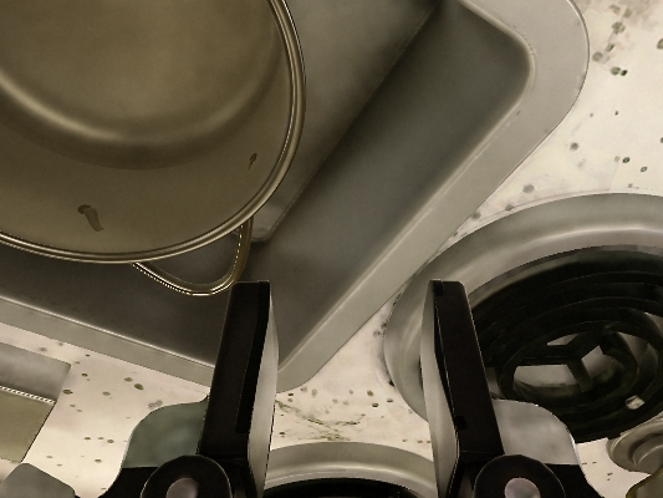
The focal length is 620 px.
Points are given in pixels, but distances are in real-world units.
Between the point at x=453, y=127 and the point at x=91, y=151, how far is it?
14.2 centimetres

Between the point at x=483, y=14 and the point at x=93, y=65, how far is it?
14.6 centimetres

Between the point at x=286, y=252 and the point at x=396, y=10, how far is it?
10.6 centimetres

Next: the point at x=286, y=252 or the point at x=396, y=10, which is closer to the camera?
the point at x=396, y=10

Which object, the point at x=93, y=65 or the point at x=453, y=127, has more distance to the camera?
the point at x=93, y=65

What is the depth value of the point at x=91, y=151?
24.1 centimetres

